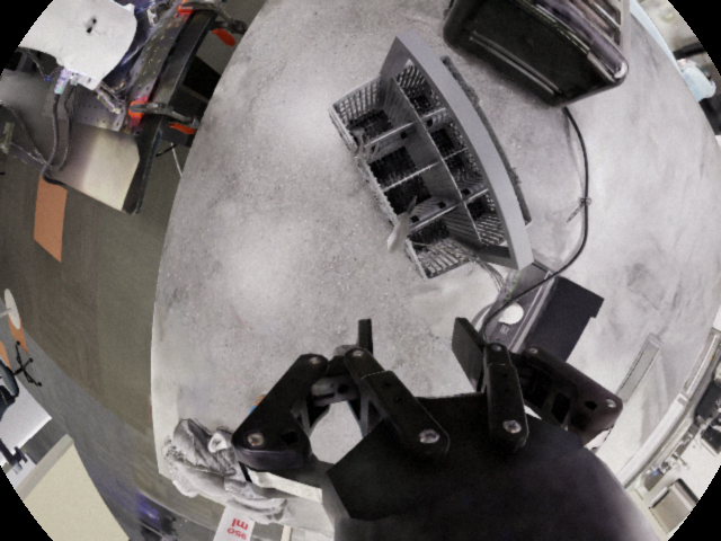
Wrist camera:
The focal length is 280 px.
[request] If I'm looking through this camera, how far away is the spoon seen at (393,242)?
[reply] Around 23.6 cm.
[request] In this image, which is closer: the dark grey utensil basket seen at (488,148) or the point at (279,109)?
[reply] It looks like the dark grey utensil basket seen at (488,148) is nearer.
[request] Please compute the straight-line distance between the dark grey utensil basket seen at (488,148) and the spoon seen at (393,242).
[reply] Roughly 10.9 cm.
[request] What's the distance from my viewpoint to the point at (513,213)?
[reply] The point at (513,213) sits about 18.4 cm away.
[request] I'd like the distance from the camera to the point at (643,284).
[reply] 42.8 cm, roughly.
